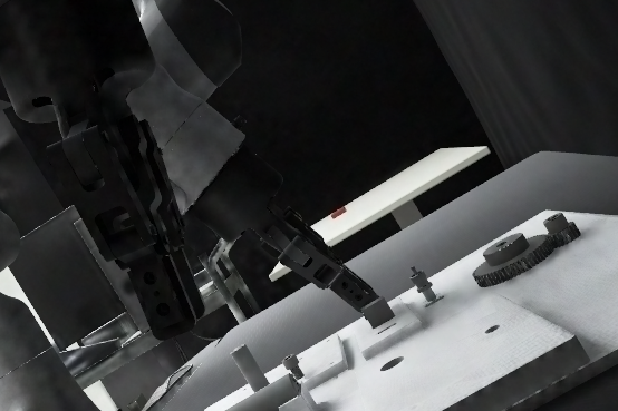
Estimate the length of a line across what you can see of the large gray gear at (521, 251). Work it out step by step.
Actual span ~ 6.1 cm
Endpoints: (473, 276), (548, 238)
Span in the image = sqrt((548 - 473)**2 + (276 - 238)**2) = 84 px
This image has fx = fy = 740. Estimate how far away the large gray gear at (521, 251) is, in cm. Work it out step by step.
Depth = focal length * actual span / span in the image = 740 * 6.1 / 84 = 53.7 cm
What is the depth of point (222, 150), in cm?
59.7
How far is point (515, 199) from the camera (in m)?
0.888
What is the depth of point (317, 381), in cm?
57.6
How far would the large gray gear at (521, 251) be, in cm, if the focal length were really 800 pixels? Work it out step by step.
Depth = focal length * actual span / span in the image = 800 * 6.1 / 84 = 58.1 cm
